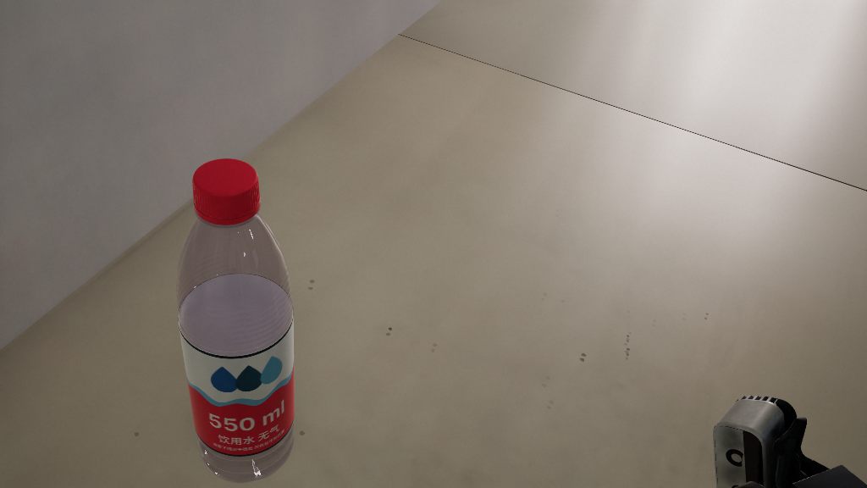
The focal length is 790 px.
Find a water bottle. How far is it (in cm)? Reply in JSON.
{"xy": [223, 272], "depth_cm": 39.1}
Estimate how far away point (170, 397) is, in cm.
55.5
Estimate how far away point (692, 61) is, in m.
1.023
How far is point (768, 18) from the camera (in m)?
1.150
